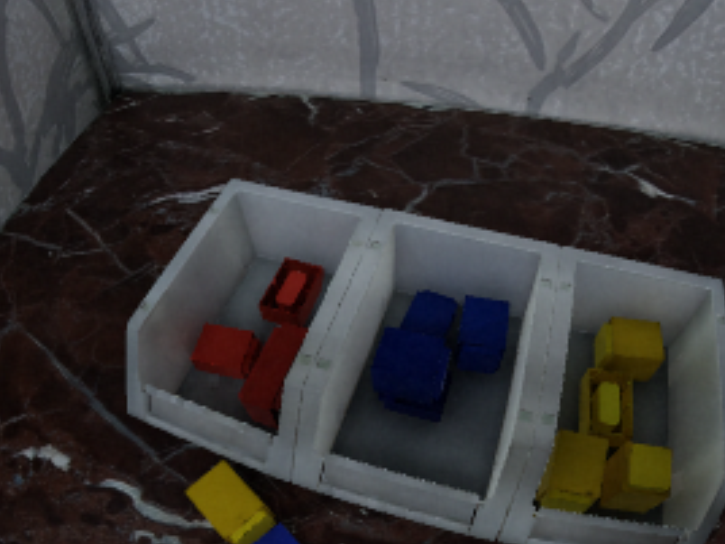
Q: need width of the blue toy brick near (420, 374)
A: About 4.3 centimeters.
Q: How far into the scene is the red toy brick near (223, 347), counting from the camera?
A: Approximately 34.7 centimeters.
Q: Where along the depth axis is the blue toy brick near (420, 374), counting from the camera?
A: Somewhere near 29.6 centimeters.
